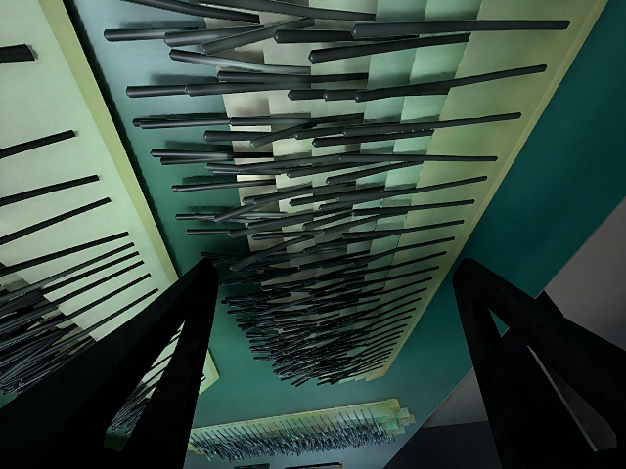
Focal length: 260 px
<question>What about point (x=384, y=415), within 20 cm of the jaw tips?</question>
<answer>Nope</answer>
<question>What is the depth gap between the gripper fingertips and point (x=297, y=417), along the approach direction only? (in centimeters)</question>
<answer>0.6 cm</answer>
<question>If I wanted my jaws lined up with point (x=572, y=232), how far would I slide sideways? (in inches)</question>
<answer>3.8 in right</answer>
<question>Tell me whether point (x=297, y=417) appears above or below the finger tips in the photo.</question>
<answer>Below</answer>
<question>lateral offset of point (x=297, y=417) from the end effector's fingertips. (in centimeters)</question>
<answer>2.8 cm left</answer>
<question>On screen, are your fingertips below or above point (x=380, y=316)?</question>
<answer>Above</answer>
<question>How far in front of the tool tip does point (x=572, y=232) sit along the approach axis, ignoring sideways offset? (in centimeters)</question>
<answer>1.0 cm</answer>
